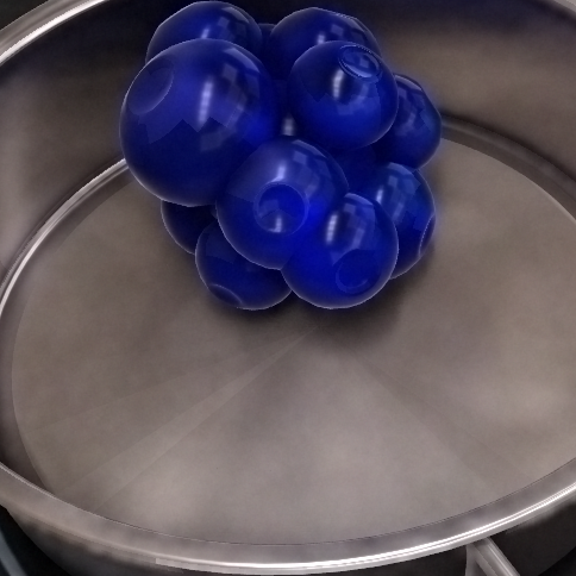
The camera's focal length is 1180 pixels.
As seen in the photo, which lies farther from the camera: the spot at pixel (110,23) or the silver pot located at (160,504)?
the spot at pixel (110,23)
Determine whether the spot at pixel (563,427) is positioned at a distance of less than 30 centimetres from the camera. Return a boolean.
true
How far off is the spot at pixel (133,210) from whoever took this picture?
18 centimetres
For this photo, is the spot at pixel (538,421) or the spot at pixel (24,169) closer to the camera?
the spot at pixel (538,421)
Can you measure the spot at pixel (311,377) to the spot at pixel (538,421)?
3 centimetres
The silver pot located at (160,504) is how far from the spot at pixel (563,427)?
5 centimetres
